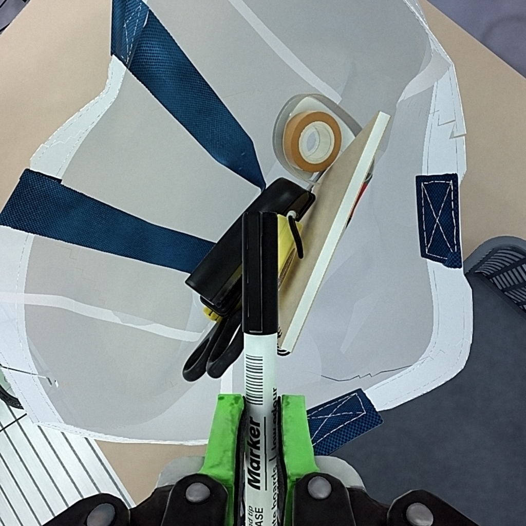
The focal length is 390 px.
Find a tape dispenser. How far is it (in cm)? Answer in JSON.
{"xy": [300, 162], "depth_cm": 31.9}
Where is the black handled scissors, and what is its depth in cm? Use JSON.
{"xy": [214, 357], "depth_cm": 27.2}
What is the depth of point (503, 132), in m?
0.382
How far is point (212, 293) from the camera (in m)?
0.276
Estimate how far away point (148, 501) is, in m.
0.085
